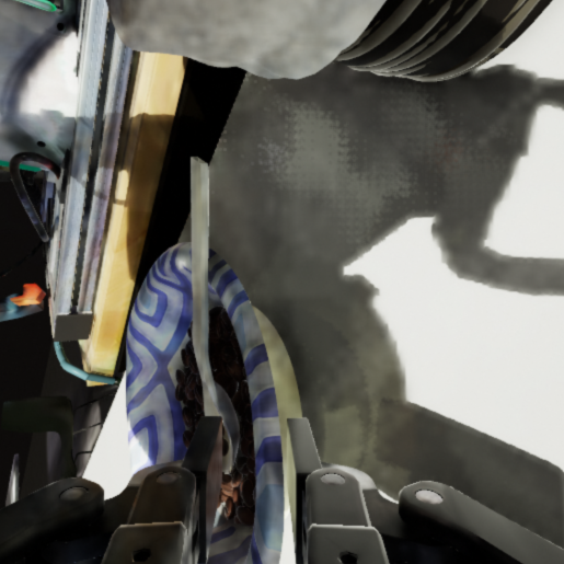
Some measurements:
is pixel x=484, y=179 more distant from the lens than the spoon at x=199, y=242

nope

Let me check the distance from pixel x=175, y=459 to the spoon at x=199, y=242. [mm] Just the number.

139

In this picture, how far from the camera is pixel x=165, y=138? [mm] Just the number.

364

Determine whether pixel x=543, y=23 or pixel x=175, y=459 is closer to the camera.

pixel x=543, y=23

